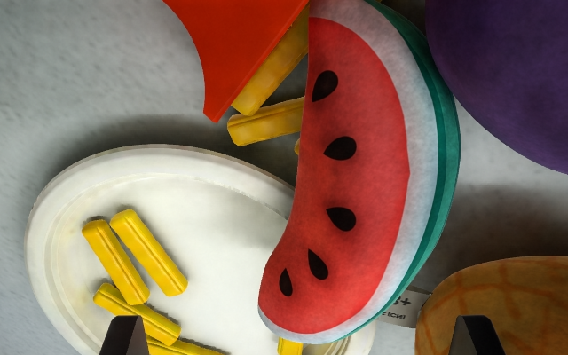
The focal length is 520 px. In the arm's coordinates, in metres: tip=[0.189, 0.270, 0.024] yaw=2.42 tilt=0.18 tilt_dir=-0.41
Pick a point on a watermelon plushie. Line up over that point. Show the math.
Watermelon plushie: pixel (356, 160)
Spot straight below the gripper: (323, 200)
Error right in the image ≈ 0.010 m
Error up in the image ≈ 0.016 m
Image right, in the arm's axes = (cos(yaw), sin(yaw)) = (cos(2.42), sin(2.42)) = (-0.751, 0.661)
Image up, in the arm's axes = (-sin(yaw), cos(yaw)) = (-0.661, -0.751)
Move = error right · image right + error up · image up = 0.010 · (-0.751, 0.661) + 0.016 · (-0.661, -0.751) = (-0.018, -0.005) m
New position = tip + move = (0.189, 0.270) + (-0.018, -0.005) = (0.171, 0.265) m
Distance to move = √((-0.018)² + (-0.005)²) = 0.019 m
Lined up to begin with (within 0.02 m)? 0.019 < 0.02, so yes
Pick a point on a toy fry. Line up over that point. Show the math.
Toy fry: pixel (110, 242)
Spot straight below the gripper: (323, 200)
Error right in the image ≈ -0.107 m
Error up in the image ≈ -0.065 m
Image right, in the arm's axes = (cos(yaw), sin(yaw)) = (cos(2.42), sin(2.42)) = (-0.751, 0.661)
Image up, in the arm's axes = (-sin(yaw), cos(yaw)) = (-0.661, -0.751)
Move = error right · image right + error up · image up = -0.107 · (-0.751, 0.661) + (-0.065) · (-0.661, -0.751) = (0.123, -0.022) m
New position = tip + move = (0.189, 0.270) + (0.123, -0.022) = (0.312, 0.248) m
Distance to move = √(0.123² + (-0.022)²) = 0.125 m
Lined up to begin with (within 0.02 m)? 0.125 ≥ 0.02, so no
